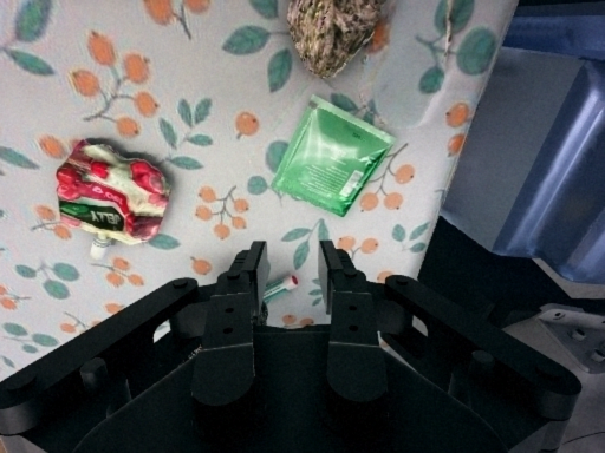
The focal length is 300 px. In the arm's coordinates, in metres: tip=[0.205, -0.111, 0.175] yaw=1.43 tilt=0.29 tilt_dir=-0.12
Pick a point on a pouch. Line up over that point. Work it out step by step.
Pouch: pixel (141, 191)
Going straight down, the gripper lands at: (291, 149)
Gap right in the image ≈ -0.140 m
Gap up in the image ≈ -0.029 m
Image right, in the arm's axes = (cos(yaw), sin(yaw)) = (cos(1.43), sin(1.43)) = (0.140, 0.990)
Image up, in the arm's axes = (-sin(yaw), cos(yaw)) = (-0.990, 0.140)
Move = gap right × image right + gap up × image up = -0.140 × (0.140, 0.990) + (-0.029) × (-0.990, 0.140) = (0.009, -0.143) m
Goal = tip + move = (0.205, -0.111) + (0.009, -0.143) = (0.214, -0.254) m
Length of the move = √(0.009² + (-0.143)²) = 0.143 m
Lined up before moving (within 0.02 m)? 0.143 ≥ 0.02, so no
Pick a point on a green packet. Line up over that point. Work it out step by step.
Green packet: pixel (339, 174)
Going straight down, the gripper lands at: (291, 149)
Gap right in the image ≈ 0.047 m
Gap up in the image ≈ -0.022 m
Image right, in the arm's axes = (cos(yaw), sin(yaw)) = (cos(1.43), sin(1.43)) = (0.140, 0.990)
Image up, in the arm's axes = (-sin(yaw), cos(yaw)) = (-0.990, 0.140)
Move = gap right × image right + gap up × image up = 0.047 × (0.140, 0.990) + (-0.022) × (-0.990, 0.140) = (0.028, 0.043) m
Goal = tip + move = (0.205, -0.111) + (0.028, 0.043) = (0.233, -0.068) m
Length of the move = √(0.028² + 0.043²) = 0.051 m
Lined up before moving (within 0.02 m)? 0.051 ≥ 0.02, so no
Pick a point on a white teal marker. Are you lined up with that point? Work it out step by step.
White teal marker: pixel (270, 293)
Going straight down, the gripper lands at: (291, 149)
Gap right in the image ≈ -0.031 m
Gap up in the image ≈ -0.187 m
Image right, in the arm's axes = (cos(yaw), sin(yaw)) = (cos(1.43), sin(1.43)) = (0.140, 0.990)
Image up, in the arm's axes = (-sin(yaw), cos(yaw)) = (-0.990, 0.140)
Move = gap right × image right + gap up × image up = -0.031 × (0.140, 0.990) + (-0.187) × (-0.990, 0.140) = (0.181, -0.057) m
Goal = tip + move = (0.205, -0.111) + (0.181, -0.057) = (0.386, -0.168) m
Length of the move = √(0.181² + (-0.057)²) = 0.190 m
Lined up (within 0.02 m)? 0.190 ≥ 0.02, so no
